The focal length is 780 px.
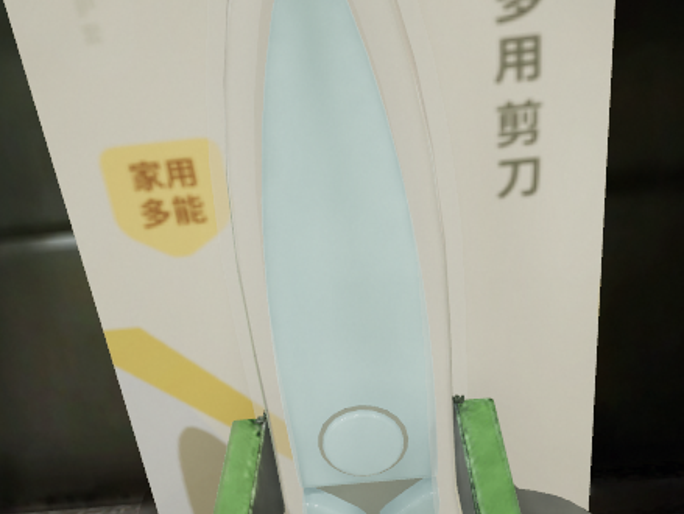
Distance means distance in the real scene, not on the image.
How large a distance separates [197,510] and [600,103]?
0.118 metres

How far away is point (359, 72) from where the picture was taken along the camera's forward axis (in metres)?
0.121

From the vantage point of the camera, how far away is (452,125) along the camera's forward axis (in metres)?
0.132

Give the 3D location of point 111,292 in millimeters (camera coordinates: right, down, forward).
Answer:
(-43, 7, 147)

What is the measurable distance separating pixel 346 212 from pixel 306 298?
1.8cm

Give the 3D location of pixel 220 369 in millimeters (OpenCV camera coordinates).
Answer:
(-24, 22, 155)

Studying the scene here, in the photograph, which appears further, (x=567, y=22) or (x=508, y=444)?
(x=508, y=444)

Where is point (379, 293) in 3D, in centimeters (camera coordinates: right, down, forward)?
(0.7, 0.7, 13.9)

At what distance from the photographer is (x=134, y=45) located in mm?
126

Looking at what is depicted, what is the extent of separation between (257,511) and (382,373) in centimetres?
3.4

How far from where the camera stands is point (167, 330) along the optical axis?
151 millimetres

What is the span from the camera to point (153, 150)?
0.440 feet

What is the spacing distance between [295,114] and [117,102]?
31 mm

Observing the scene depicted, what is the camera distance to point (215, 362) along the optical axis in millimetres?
154

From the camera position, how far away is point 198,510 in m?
0.172

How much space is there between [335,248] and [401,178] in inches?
0.65

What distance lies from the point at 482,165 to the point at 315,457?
6.7cm

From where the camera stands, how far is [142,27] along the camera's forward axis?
12.5 cm

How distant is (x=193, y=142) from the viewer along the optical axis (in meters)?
0.134

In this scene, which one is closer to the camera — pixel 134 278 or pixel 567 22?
pixel 567 22
